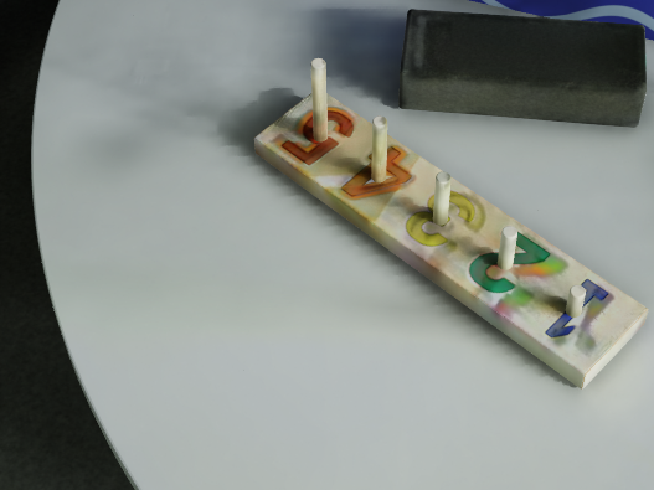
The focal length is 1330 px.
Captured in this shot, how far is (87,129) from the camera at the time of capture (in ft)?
2.334

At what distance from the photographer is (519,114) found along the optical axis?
70.4cm

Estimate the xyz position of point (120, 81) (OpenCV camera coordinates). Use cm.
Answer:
(-11.4, -9.1, 73.3)

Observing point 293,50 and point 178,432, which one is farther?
point 293,50

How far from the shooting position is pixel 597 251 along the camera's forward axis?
0.656 metres

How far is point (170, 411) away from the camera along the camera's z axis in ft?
1.990

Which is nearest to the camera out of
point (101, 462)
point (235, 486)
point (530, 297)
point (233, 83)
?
point (235, 486)

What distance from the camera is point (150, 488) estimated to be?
1.914 feet

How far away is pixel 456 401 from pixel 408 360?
30 millimetres

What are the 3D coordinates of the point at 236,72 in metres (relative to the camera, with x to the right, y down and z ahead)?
(-0.050, -0.096, 0.735)

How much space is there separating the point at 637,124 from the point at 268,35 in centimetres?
21.1

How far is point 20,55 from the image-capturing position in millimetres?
2254

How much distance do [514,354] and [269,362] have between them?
0.114 m

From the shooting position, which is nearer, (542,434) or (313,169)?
(542,434)

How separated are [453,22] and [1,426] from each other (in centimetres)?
128.2

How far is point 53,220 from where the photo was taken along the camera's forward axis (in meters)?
0.674

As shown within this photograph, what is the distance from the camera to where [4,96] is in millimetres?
2198
